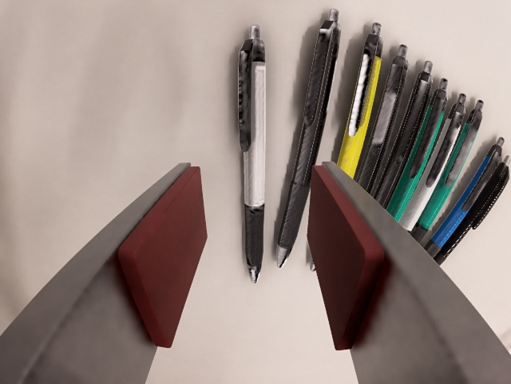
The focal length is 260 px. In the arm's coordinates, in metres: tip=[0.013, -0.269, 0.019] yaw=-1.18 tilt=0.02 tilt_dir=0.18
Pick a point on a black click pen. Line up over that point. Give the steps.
Black click pen: pixel (384, 130)
Where the gripper would land: (258, 159)
Error right in the picture ≈ 0.061 m
Error up in the picture ≈ 0.016 m
Picture right, in the arm's axes = (cos(yaw), sin(yaw)) = (cos(-1.18), sin(-1.18)) = (0.381, -0.925)
Picture up, in the arm's axes = (-sin(yaw), cos(yaw)) = (0.925, 0.381)
Move = error right · picture right + error up · picture up = 0.061 · (0.381, -0.925) + 0.016 · (0.925, 0.381) = (0.038, -0.050) m
Target = tip + move = (0.013, -0.269) + (0.038, -0.050) = (0.051, -0.319) m
Distance to move = √(0.038² + (-0.050)²) = 0.063 m
Lined up before the move (within 0.02 m)? 0.063 ≥ 0.02, so no
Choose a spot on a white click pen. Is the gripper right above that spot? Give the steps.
White click pen: pixel (255, 182)
Where the gripper would land: (258, 159)
Error right in the picture ≈ -0.001 m
Error up in the picture ≈ -0.011 m
Picture right, in the arm's axes = (cos(yaw), sin(yaw)) = (cos(-1.18), sin(-1.18)) = (0.381, -0.925)
Picture up, in the arm's axes = (-sin(yaw), cos(yaw)) = (0.925, 0.381)
Move = error right · picture right + error up · picture up = -0.001 · (0.381, -0.925) + (-0.011) · (0.925, 0.381) = (-0.011, -0.003) m
Target = tip + move = (0.013, -0.269) + (-0.011, -0.003) = (0.002, -0.272) m
Distance to move = √((-0.011)² + (-0.003)²) = 0.011 m
Lined up (within 0.02 m)? 0.011 < 0.02, so yes
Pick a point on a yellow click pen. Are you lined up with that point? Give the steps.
Yellow click pen: pixel (353, 143)
Where the gripper would land: (258, 159)
Error right in the picture ≈ 0.047 m
Error up in the picture ≈ 0.008 m
Picture right, in the arm's axes = (cos(yaw), sin(yaw)) = (cos(-1.18), sin(-1.18)) = (0.381, -0.925)
Picture up, in the arm's axes = (-sin(yaw), cos(yaw)) = (0.925, 0.381)
Move = error right · picture right + error up · picture up = 0.047 · (0.381, -0.925) + 0.008 · (0.925, 0.381) = (0.025, -0.040) m
Target = tip + move = (0.013, -0.269) + (0.025, -0.040) = (0.038, -0.309) m
Distance to move = √(0.025² + (-0.040)²) = 0.047 m
Lined up (within 0.02 m)? 0.047 ≥ 0.02, so no
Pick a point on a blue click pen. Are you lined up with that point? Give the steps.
Blue click pen: pixel (472, 191)
Where the gripper would land: (258, 159)
Error right in the picture ≈ 0.137 m
Error up in the picture ≈ -0.016 m
Picture right, in the arm's axes = (cos(yaw), sin(yaw)) = (cos(-1.18), sin(-1.18)) = (0.381, -0.925)
Picture up, in the arm's axes = (-sin(yaw), cos(yaw)) = (0.925, 0.381)
Move = error right · picture right + error up · picture up = 0.137 · (0.381, -0.925) + (-0.016) · (0.925, 0.381) = (0.037, -0.133) m
Target = tip + move = (0.013, -0.269) + (0.037, -0.133) = (0.050, -0.402) m
Distance to move = √(0.037² + (-0.133)²) = 0.138 m
Lined up (within 0.02 m)? 0.138 ≥ 0.02, so no
